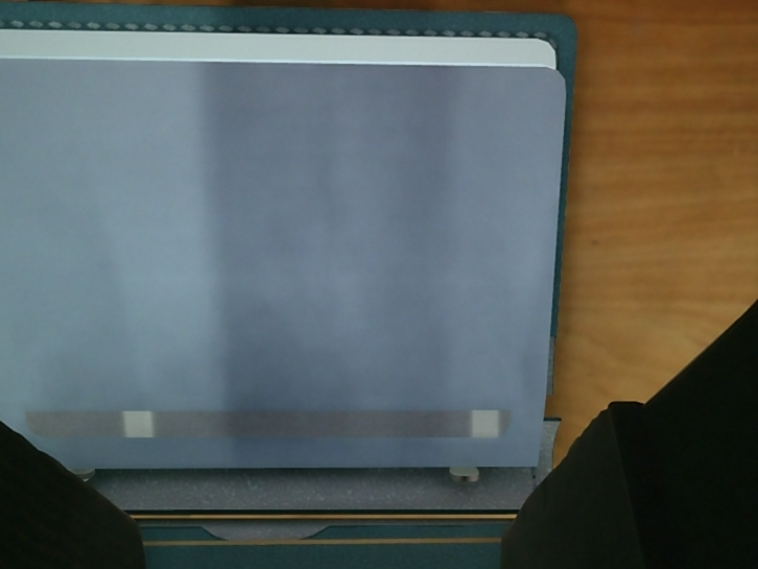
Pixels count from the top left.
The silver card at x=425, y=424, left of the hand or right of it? Right.
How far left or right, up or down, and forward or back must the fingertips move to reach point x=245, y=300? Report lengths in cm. 1.4 centimeters to the left / 1.8 centimeters up / 3.8 centimeters forward.
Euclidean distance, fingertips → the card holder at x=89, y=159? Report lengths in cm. 6.8 centimeters.
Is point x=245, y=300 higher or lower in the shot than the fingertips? Higher.
